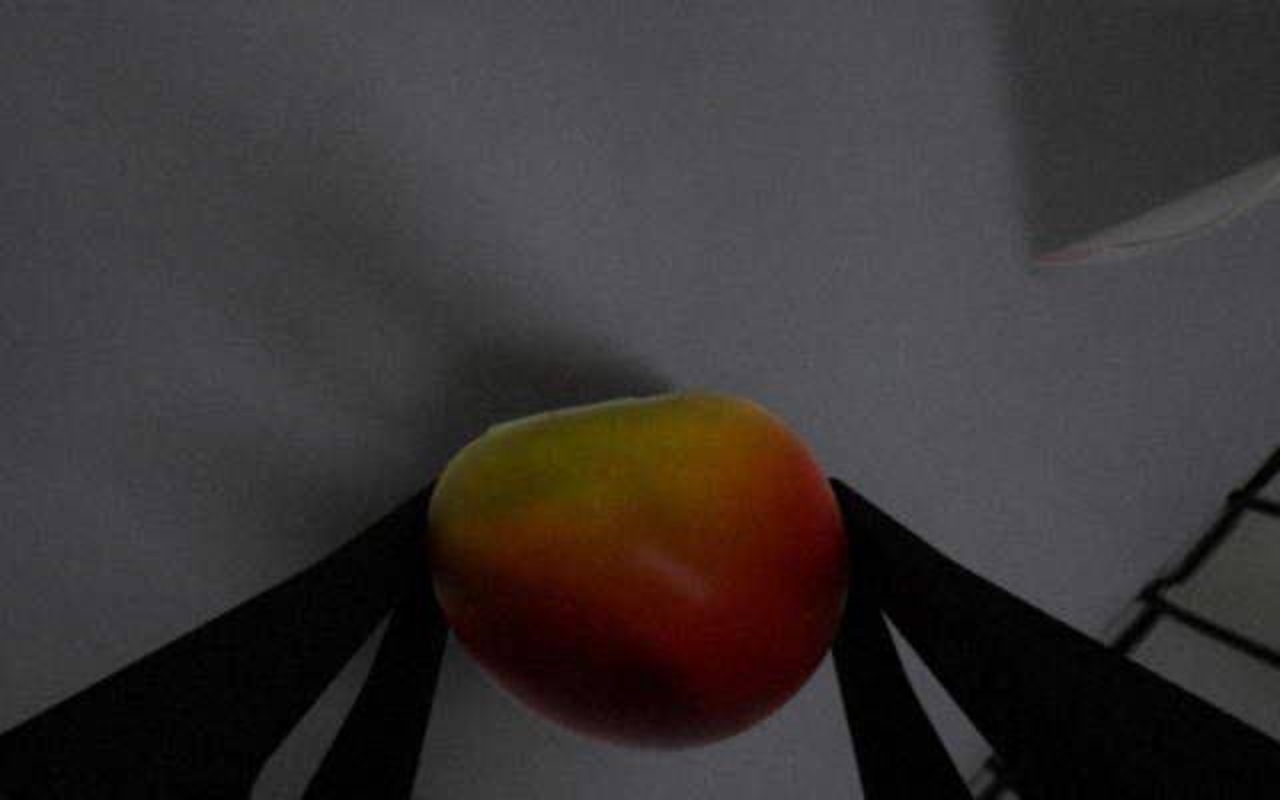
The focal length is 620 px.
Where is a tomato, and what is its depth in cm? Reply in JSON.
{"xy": [669, 639], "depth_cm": 7.3}
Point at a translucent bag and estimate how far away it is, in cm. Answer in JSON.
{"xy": [1133, 243], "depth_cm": 16.5}
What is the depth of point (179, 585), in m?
0.15
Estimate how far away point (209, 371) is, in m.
0.14
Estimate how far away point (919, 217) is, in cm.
17.1
